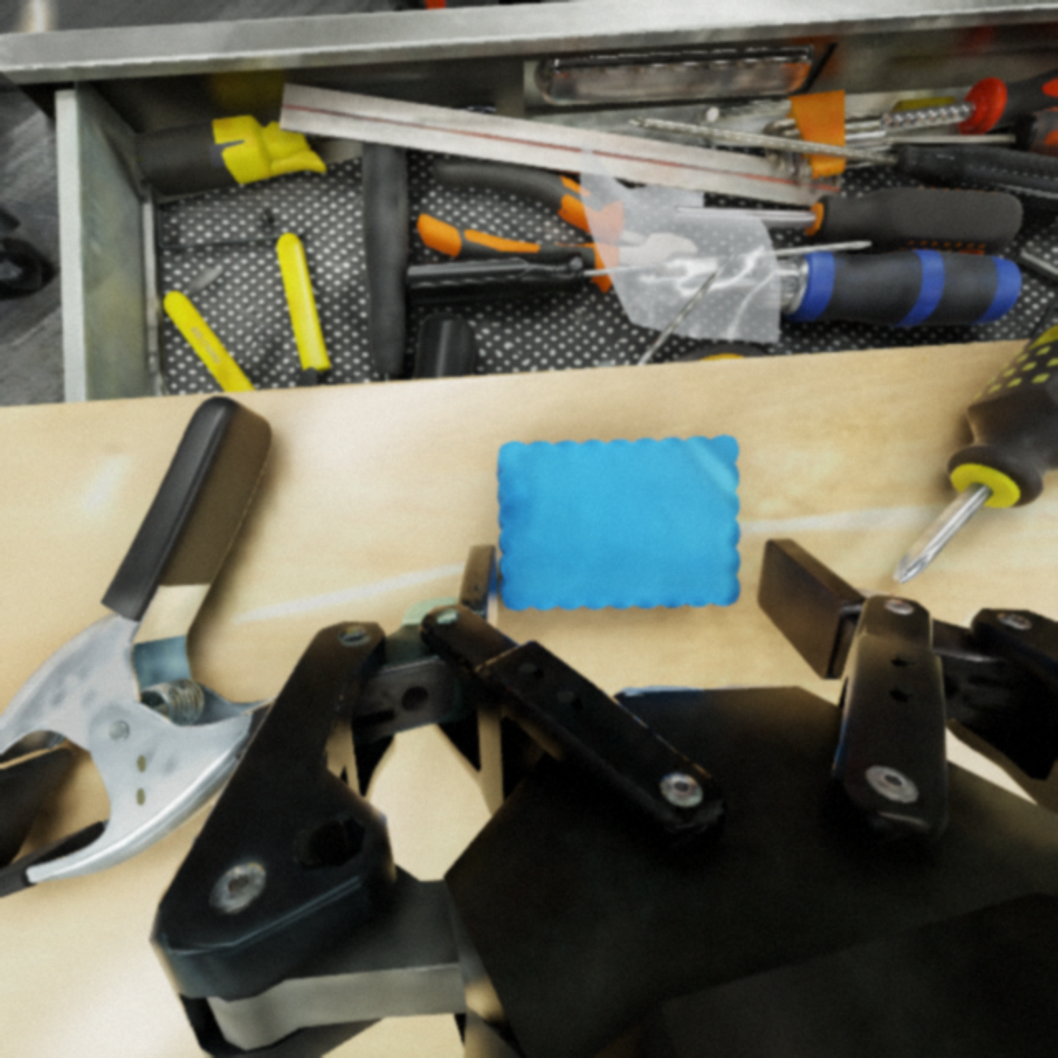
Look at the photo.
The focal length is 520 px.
Q1. Jaw opening for the blue block seen at x=678, y=519, in inches?
A1. 1.7 inches

Q2. what is distance between the black orange screwdriver seen at x=916, y=214 and the blue block seen at x=678, y=519
[inches]
A2. 10.2 inches

Q3. Depth-wise, which is further back, the blue block seen at x=678, y=519 or the clear plastic bag?
A3. the clear plastic bag

Q4. So how long's the blue block seen at x=678, y=519, in inches?
A4. 2.4 inches

Q5. Can you tell how far the silver black spring clamp seen at x=169, y=733 is from the camera, in inches?
A5. 5.4 inches

